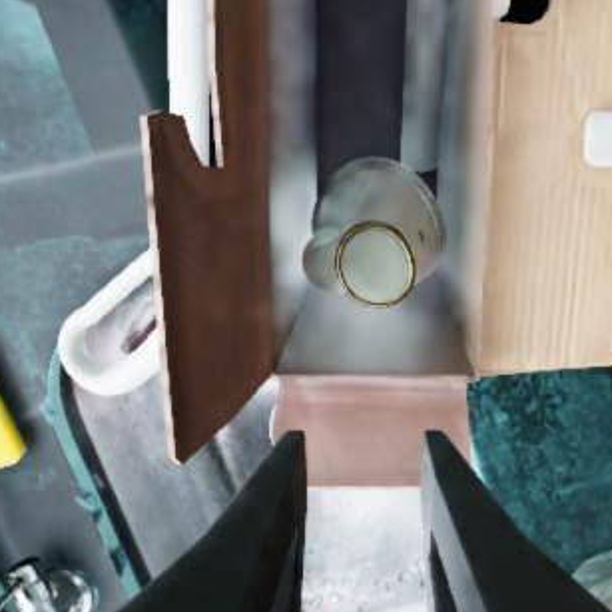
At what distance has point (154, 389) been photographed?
67.5 cm

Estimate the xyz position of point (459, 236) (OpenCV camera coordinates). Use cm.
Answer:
(8.0, -3.7, 33.0)

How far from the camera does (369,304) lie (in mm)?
282

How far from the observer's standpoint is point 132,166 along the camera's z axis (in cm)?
47.8

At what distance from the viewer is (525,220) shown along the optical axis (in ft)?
0.834

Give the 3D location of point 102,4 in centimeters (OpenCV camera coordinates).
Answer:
(-13.5, -20.6, 45.0)

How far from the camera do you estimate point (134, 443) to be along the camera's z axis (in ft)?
2.108

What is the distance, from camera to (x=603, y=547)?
0.519 meters

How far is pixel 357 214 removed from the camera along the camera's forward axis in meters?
0.298

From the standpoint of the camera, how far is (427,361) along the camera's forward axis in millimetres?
292

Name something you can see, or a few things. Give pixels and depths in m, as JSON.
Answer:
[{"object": "chrome tap", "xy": [36, 597], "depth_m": 0.540}]

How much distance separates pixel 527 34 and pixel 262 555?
22.5 centimetres

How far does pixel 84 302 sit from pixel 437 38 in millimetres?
315

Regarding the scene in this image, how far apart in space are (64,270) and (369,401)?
12.46 inches
